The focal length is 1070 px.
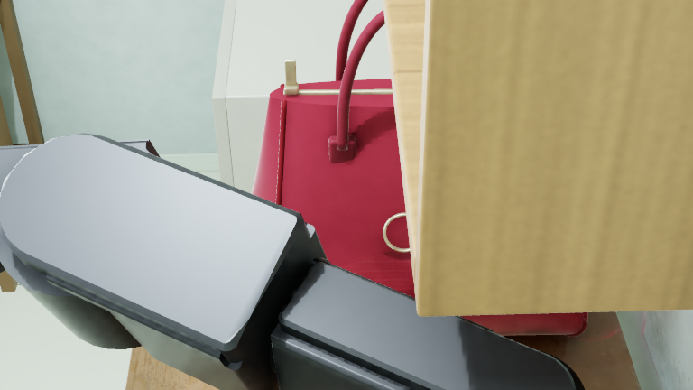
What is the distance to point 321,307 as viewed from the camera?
538mm

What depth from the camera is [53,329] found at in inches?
89.42

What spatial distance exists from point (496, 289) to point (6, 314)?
204.9 cm

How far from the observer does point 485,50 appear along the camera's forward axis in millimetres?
362

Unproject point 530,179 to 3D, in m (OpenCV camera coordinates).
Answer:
(0.068, -0.006, 0.397)

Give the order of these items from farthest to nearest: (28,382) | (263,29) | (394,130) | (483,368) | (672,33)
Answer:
(28,382), (263,29), (394,130), (483,368), (672,33)

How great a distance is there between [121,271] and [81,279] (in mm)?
21

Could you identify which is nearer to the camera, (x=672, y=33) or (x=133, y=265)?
(x=672, y=33)

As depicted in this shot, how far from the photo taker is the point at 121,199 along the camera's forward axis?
559 mm

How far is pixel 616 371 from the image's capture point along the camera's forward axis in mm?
975

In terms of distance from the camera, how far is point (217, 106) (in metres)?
1.52

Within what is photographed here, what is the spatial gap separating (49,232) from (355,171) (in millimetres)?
365

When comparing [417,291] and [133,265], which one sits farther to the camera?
[133,265]

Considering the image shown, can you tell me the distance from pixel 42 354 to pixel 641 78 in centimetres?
201.8

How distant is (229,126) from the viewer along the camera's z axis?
5.062 ft

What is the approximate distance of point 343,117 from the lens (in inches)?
33.59

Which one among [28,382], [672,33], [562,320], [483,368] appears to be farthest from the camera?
[28,382]

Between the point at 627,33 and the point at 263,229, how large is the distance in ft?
0.77

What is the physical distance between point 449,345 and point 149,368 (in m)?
0.53

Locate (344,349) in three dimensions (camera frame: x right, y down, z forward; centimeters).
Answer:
(-0.1, 7.6, 52.3)

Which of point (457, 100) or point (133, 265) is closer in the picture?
point (457, 100)

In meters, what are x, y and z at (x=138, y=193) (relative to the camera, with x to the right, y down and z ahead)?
(-0.109, -0.001, 0.559)

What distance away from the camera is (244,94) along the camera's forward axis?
4.968 feet
